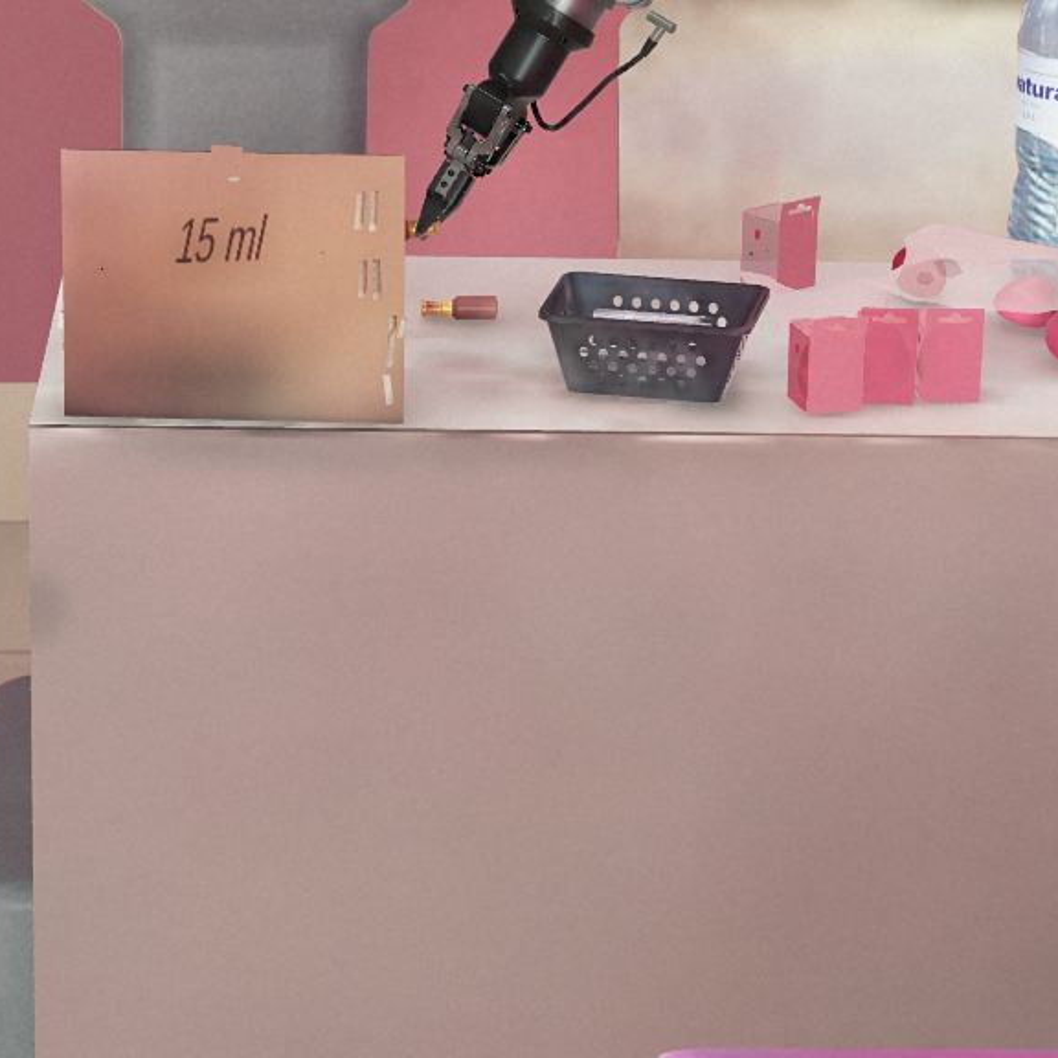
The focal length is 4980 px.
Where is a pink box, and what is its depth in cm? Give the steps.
Pixel: (812, 364)
Edge pixels: (788, 363), (863, 366)
Size in the image = sqrt((863 - 788)^2 + (366 - 363)^2) = 75 px
True size: about 5.7 cm
Depth = focal length * true size / size in the image = 4980 * 5.7 / 75 = 378.5 cm
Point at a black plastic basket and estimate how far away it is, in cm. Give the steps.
Pixel: (574, 311)
Edge pixels: (549, 330), (745, 344)
Size in the image = sqrt((745 - 549)^2 + (344 - 330)^2) = 196 px
True size: about 14.5 cm
Depth = focal length * true size / size in the image = 4980 * 14.5 / 196 = 368.4 cm
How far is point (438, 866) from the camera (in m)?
3.690
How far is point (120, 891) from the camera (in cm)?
369.5
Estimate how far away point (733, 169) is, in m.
4.708
